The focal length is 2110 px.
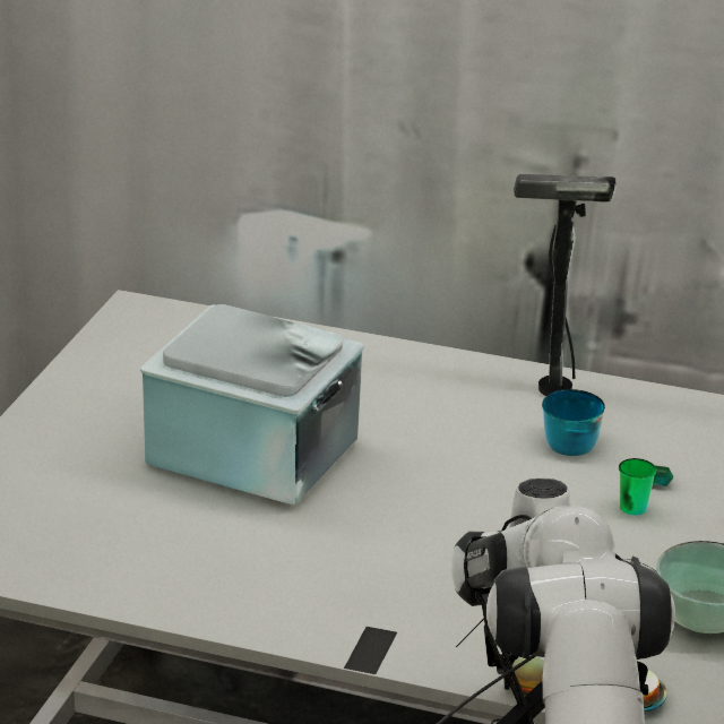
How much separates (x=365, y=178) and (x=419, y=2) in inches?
14.27

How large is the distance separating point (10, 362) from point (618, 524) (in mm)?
1515

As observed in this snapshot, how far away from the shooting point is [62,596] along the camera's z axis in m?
3.258

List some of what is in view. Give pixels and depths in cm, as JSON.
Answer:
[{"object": "green cup", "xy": [637, 488], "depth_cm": 343.0}, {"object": "pale teal box", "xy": [215, 390], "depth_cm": 342.6}, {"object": "blue round container", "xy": [565, 415], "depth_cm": 367.6}]

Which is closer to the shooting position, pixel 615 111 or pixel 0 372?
pixel 615 111

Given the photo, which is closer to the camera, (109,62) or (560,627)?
(560,627)

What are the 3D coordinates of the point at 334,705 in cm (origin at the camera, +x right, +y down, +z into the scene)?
(-5.6, 69.5, 426.0)

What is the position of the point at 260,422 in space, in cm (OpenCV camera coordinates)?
(-16.4, 9.8, 341.6)

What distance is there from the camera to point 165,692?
14.071 ft

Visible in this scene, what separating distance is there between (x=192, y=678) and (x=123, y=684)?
0.142m

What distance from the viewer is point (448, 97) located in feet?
12.488

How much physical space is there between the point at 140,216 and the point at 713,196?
3.708 feet

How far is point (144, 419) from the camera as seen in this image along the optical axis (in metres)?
3.532

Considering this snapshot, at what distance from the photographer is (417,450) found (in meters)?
3.627

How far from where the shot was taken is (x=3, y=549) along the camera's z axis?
132.48 inches

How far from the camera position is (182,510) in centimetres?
346.3

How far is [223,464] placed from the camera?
3.493m

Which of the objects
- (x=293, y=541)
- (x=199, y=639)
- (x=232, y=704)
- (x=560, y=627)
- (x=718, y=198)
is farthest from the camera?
(x=232, y=704)
